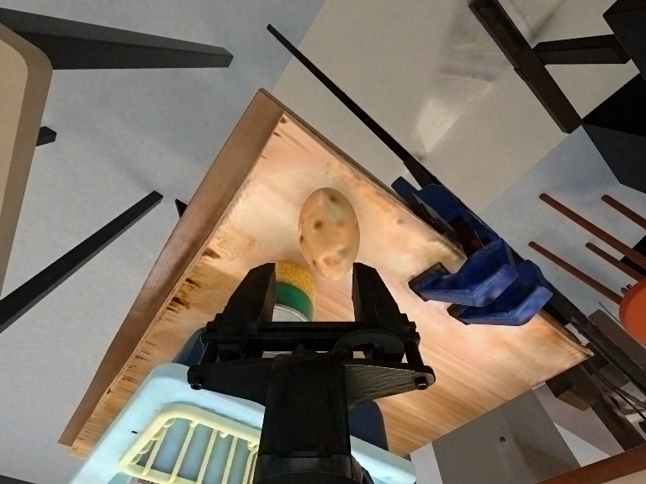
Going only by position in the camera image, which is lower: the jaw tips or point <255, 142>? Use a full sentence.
The jaw tips are lower in the camera image.
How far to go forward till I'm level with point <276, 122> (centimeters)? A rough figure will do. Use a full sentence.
The forward distance from the fingertips along the tool axis to point <276, 122> is 8 cm.
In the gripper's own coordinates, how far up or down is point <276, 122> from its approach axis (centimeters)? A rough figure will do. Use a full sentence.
For the arm to point straight at point <276, 122>, its up/down shift in the tool frame is 8 cm up.
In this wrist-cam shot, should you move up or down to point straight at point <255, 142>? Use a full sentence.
Per the wrist feed, pointing the jaws at point <255, 142> needs a move up.
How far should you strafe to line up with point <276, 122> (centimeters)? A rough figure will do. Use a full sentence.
The off-center distance of point <276, 122> from the gripper centerline is 3 cm left.
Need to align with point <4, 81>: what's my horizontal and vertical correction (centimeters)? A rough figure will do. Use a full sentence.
You point straight at point <4, 81> after moving 21 cm left and 10 cm up.
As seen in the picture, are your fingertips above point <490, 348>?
Yes.
